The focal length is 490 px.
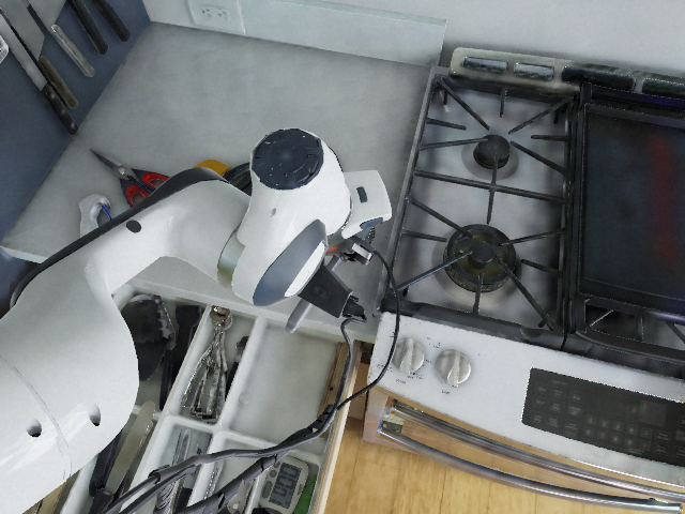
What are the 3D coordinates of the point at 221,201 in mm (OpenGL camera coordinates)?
(-123, 56, -496)

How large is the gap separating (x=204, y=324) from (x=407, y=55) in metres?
0.698

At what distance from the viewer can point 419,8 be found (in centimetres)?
97.5

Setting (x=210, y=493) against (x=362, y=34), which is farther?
(x=362, y=34)

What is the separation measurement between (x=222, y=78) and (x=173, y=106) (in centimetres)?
12.1

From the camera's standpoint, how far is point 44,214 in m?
0.895

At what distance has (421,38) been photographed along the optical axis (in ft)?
3.299

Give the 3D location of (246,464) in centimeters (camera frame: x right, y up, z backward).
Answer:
(-16.3, -35.3, -83.6)

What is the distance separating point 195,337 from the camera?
893 mm

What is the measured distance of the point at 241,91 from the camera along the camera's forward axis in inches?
40.74

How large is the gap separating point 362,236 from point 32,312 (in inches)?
20.44

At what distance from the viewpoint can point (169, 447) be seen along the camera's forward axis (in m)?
0.851

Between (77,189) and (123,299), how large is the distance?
0.225 meters

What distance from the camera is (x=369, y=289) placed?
81.7 centimetres

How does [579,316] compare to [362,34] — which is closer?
[579,316]

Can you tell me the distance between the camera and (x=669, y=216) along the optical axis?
31.38 inches

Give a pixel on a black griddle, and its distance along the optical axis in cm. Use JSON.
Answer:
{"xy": [634, 206], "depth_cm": 80.8}

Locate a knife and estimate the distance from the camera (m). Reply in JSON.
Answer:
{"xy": [9, 38], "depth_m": 0.780}

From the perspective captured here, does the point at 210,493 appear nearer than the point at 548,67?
Yes
